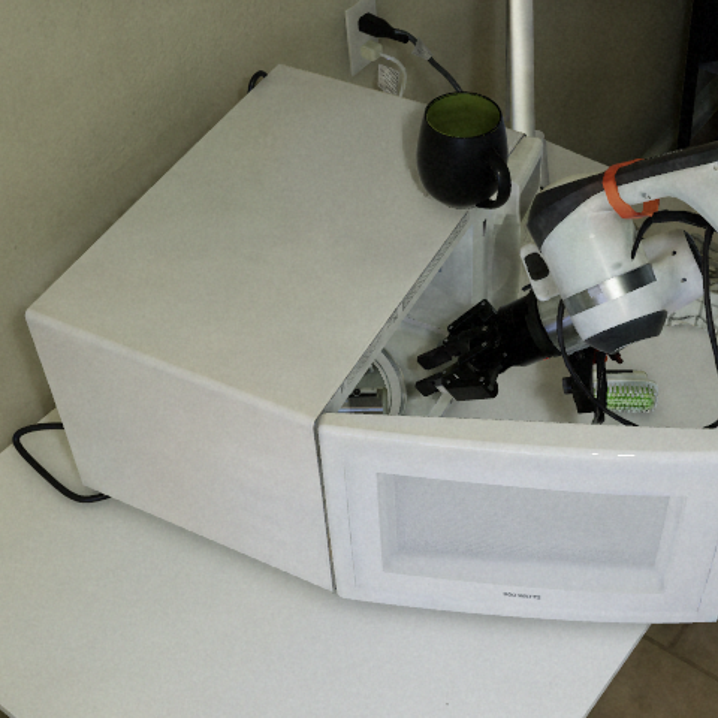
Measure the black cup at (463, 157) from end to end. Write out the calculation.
Real span ≈ 13.1 cm
Edge pixels: (463, 91), (463, 209)
Span in pixels = 209 - 91 = 118 px
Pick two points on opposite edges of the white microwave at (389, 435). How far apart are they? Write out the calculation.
Real span ≈ 45.2 cm
Edge pixels: (342, 596), (457, 209)
Span in pixels = sqrt((457 - 342)^2 + (596 - 209)^2) = 404 px
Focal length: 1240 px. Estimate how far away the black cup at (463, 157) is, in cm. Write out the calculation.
Depth = focal length * real span / span in pixels = 1240 * 13.1 / 118 = 137.7 cm
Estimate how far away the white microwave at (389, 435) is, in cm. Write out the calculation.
Depth = focal length * real span / span in pixels = 1240 * 45.2 / 404 = 138.7 cm
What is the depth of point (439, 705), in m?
1.316
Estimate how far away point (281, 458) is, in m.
1.255
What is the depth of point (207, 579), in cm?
142.9
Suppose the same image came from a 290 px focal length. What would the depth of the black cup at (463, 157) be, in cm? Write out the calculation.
Depth = focal length * real span / span in pixels = 290 * 13.1 / 118 = 32.2 cm
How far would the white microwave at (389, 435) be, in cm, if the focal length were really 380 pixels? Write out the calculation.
Depth = focal length * real span / span in pixels = 380 * 45.2 / 404 = 42.5 cm
